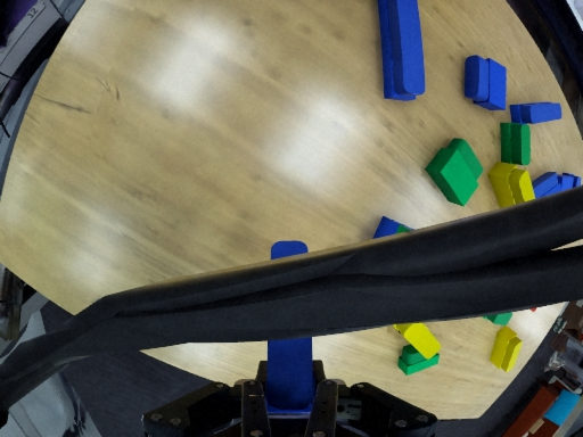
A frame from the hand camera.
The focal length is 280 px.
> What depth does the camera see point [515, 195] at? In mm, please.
307 mm.
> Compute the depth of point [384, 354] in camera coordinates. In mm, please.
387 mm.
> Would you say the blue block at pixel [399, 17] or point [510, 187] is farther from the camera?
Point [510, 187].
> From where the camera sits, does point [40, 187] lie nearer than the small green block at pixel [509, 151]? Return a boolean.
True
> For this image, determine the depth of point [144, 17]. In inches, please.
8.4 in.
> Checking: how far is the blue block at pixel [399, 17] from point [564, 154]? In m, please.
0.483 m.
